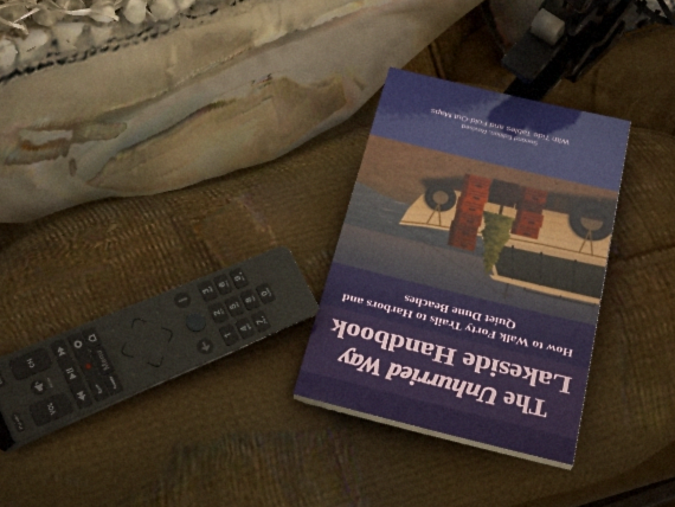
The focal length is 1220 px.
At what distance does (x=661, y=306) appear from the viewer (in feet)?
2.315

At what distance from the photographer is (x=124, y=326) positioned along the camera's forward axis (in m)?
0.636

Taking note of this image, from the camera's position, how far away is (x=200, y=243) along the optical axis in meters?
0.722

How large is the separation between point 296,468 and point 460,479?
0.093 metres

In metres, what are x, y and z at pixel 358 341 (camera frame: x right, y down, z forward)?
(0.011, 0.049, 0.673)

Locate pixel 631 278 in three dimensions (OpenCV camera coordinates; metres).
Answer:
(0.171, 0.015, 0.712)

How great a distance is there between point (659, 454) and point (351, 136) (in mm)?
292

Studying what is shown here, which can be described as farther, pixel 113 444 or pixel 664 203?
pixel 664 203

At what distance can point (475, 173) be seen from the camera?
2.397 ft

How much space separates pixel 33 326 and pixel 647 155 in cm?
38.2

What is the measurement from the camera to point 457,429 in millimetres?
651

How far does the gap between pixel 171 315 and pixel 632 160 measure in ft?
1.002

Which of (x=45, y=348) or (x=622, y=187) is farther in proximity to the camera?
(x=622, y=187)

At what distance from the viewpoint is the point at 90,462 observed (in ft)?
2.028

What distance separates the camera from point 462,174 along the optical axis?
730 mm

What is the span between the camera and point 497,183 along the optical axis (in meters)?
0.728
